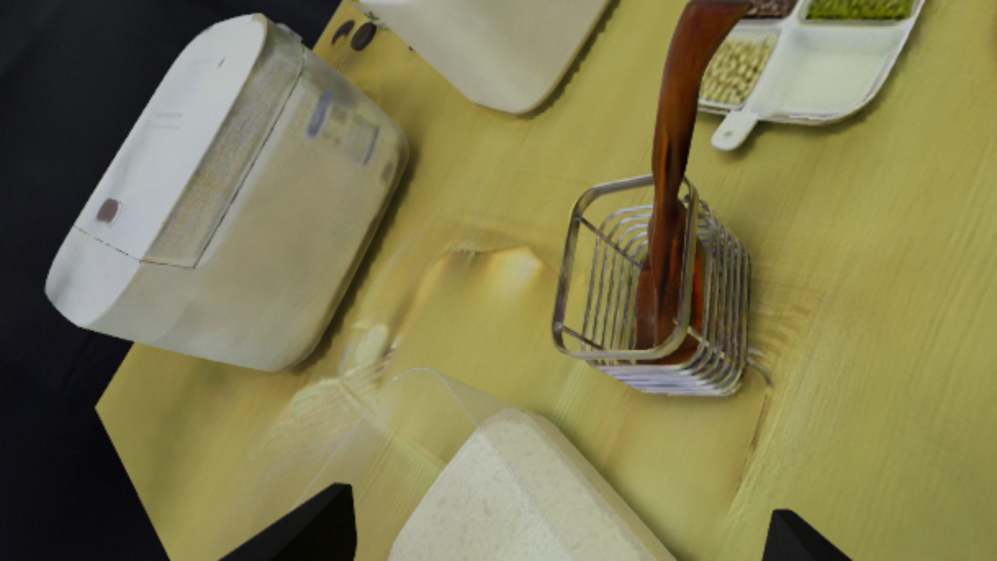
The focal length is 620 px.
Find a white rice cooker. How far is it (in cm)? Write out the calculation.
Position in the image: (226, 237)
Edge pixels: (158, 346), (328, 63)
Size in the image = √((328 - 158)² + (346 - 63)²) = 330 px
Physical size ≈ 27.6 cm
Distance = focal length · physical size / size in the image = 620 · 27.6 / 330 = 51.9 cm
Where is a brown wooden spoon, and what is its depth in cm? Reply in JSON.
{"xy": [704, 26], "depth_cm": 23.1}
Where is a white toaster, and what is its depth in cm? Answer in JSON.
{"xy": [508, 53], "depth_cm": 50.9}
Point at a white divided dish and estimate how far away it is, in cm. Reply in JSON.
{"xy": [858, 59], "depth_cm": 39.8}
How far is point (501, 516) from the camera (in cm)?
37.0
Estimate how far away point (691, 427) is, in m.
0.361
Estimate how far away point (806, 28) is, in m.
0.415
